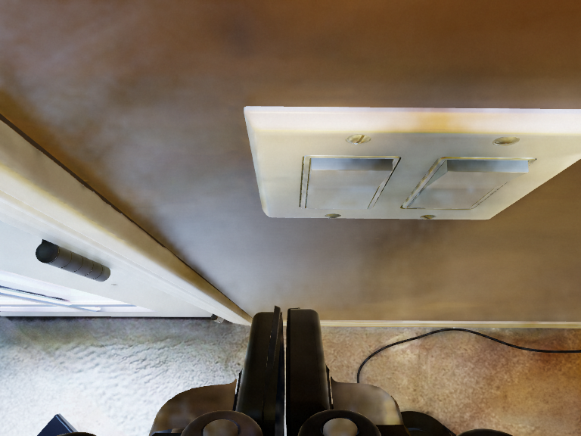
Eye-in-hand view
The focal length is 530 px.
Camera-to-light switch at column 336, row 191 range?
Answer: 21.6 centimetres
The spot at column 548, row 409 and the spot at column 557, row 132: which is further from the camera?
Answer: the spot at column 548, row 409
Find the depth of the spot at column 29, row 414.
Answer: 132.3 centimetres
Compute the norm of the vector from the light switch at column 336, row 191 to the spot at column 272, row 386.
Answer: 13.5 centimetres
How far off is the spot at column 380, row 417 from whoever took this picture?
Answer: 8.5 centimetres
